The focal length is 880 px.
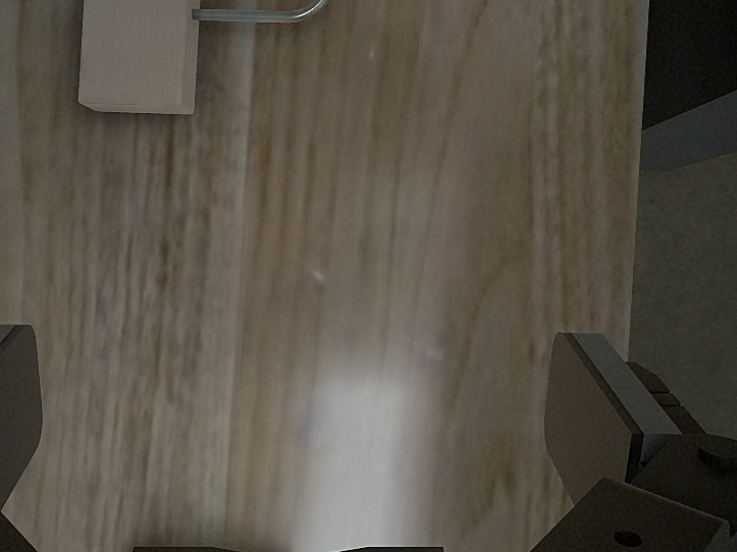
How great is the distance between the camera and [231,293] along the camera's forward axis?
238mm

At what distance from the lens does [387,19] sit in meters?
0.241

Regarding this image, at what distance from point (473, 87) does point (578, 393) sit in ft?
0.422

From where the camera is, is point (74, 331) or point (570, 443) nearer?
point (570, 443)

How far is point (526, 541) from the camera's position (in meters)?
0.244

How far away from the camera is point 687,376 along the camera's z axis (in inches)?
45.00

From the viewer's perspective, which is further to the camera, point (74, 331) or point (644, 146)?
point (644, 146)

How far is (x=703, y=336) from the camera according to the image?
1.144 metres

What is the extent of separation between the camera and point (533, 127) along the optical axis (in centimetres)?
24.3

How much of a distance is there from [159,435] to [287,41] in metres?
0.112

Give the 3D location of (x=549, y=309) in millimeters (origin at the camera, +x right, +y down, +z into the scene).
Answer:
(50, 9, 244)

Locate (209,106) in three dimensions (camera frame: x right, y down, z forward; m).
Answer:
(-0.043, -0.046, 0.237)

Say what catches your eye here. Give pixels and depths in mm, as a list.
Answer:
- wooden trouser hanger [126, 73]: 221 mm

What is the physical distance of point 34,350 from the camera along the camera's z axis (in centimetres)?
14.2

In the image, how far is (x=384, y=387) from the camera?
24.1cm

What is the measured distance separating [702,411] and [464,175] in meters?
1.010

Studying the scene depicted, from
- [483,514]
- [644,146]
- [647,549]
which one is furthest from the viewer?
[644,146]

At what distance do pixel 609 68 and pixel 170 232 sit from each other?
0.129 metres
